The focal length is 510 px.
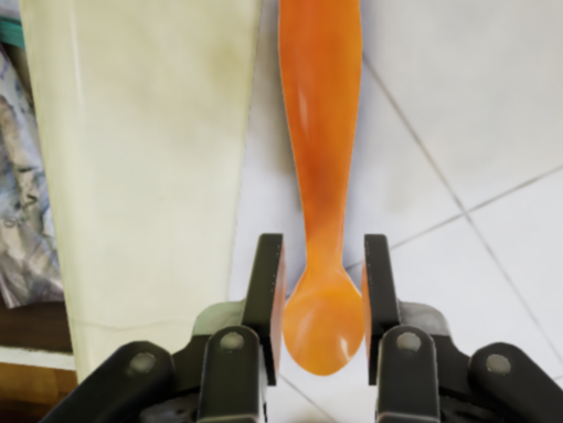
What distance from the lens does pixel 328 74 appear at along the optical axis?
5.39 inches

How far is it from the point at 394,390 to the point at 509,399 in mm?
23

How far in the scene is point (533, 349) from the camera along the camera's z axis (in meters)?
0.210

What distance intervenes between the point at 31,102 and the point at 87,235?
0.244 metres

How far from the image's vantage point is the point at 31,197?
1.309 feet

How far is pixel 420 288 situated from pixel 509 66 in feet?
0.296

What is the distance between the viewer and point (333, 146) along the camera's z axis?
14.9 cm

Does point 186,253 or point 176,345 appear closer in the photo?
point 186,253

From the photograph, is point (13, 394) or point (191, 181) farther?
point (13, 394)

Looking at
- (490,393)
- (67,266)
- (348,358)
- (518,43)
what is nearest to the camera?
(490,393)

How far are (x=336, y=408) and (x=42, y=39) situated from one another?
0.645ft

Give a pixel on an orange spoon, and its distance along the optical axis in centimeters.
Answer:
(321, 54), 13.4 centimeters

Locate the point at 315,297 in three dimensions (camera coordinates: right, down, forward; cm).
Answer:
(1.3, 3.3, 19.4)

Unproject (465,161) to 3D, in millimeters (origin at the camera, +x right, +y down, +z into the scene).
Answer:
(59, -16, 159)

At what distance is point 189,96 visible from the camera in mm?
151

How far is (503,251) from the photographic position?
179 mm

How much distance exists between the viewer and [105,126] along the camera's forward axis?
0.153 meters

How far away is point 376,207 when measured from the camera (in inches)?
6.79
